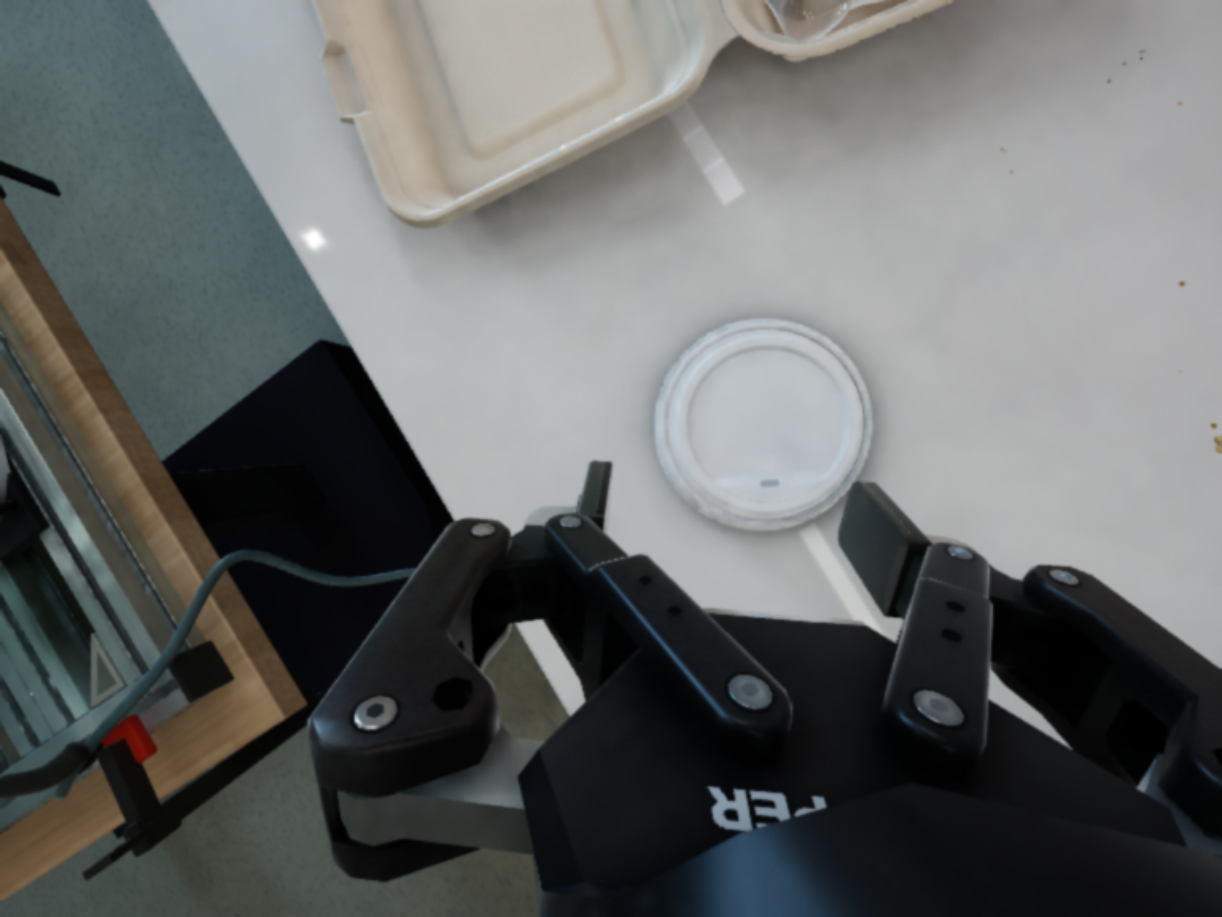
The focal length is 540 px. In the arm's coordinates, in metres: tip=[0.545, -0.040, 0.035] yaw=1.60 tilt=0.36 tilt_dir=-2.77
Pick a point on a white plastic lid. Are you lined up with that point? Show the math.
White plastic lid: at (764, 419)
Spot straight below the gripper: (715, 476)
Error right in the picture: about 0.018 m
Error up in the picture: about 0.025 m
Picture right, in the arm's axes = (cos(yaw), sin(yaw)) = (cos(1.60), sin(1.60)) = (-0.029, 1.000)
Picture up, in the arm's axes = (-sin(yaw), cos(yaw)) = (-1.000, -0.029)
Move = error right * picture right + error up * picture up = 0.018 * (-0.029, 1.000) + 0.025 * (-1.000, -0.029) = (-0.026, 0.017) m
Goal = tip + move = (0.545, -0.040) + (-0.026, 0.017) = (0.519, -0.023) m
Length of the move = sqrt((-0.026)^2 + 0.017^2) = 0.031 m
Lined up (within 0.02 m)? 0.031 >= 0.02, so no
